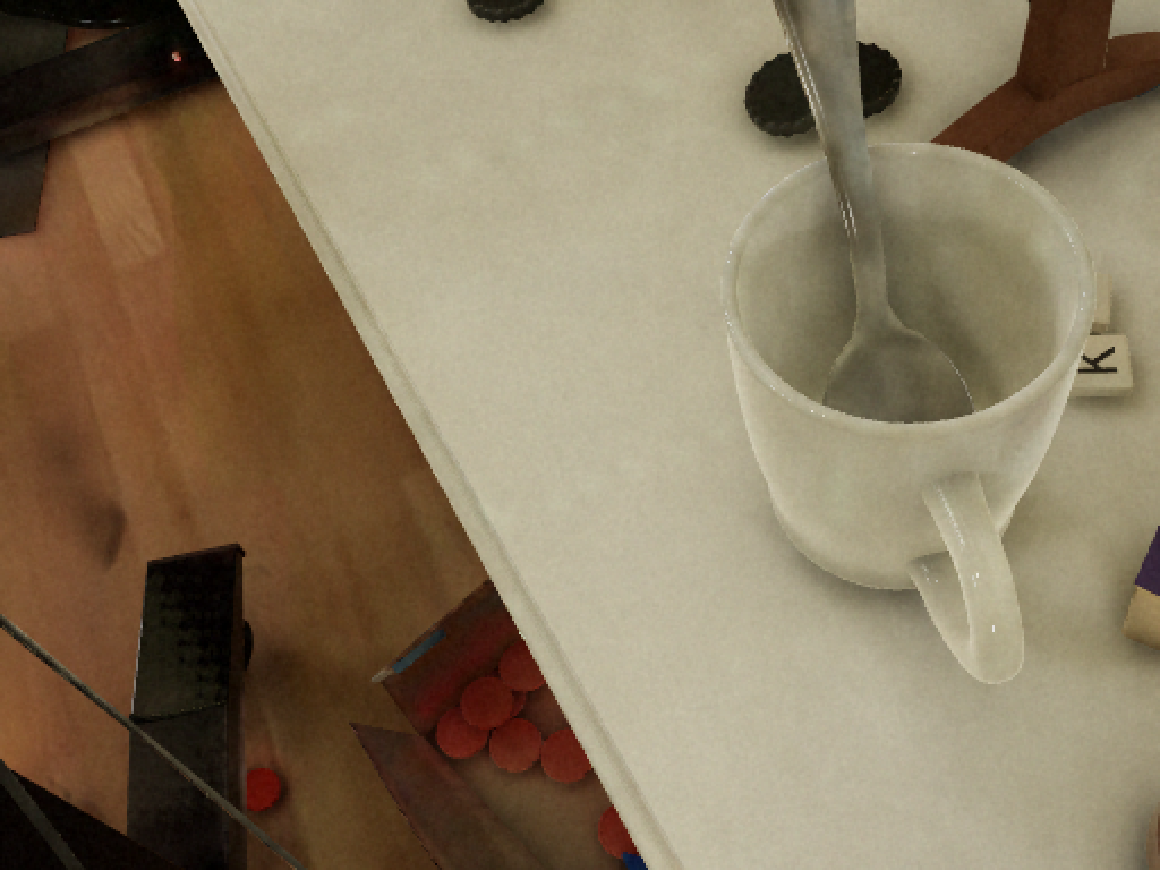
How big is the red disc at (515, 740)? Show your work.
Physical size ≈ 3.3 cm
Edges: (515, 718), (515, 772)
Apparent size = 772 - 718 = 54 px
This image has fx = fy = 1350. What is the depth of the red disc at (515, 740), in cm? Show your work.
Distance from the camera = focal length × physical size / apparent size = 1350 × 3.3 / 54 = 82.5 cm
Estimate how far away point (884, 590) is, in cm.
37.1
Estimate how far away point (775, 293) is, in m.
0.346
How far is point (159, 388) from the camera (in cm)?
124.1
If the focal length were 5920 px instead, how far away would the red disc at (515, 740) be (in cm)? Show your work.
Distance from the camera = focal length × physical size / apparent size = 5920 × 3.3 / 54 = 361.8 cm
